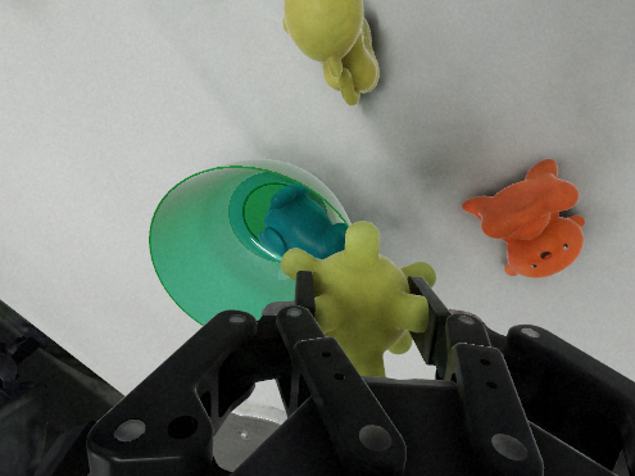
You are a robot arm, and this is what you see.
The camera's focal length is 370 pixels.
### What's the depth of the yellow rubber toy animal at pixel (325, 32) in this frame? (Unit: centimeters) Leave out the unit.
17.7

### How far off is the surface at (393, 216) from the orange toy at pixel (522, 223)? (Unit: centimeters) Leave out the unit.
9.4

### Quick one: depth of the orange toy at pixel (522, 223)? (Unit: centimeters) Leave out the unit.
24.6

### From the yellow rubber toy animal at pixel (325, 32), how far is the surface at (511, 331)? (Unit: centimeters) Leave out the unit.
15.1

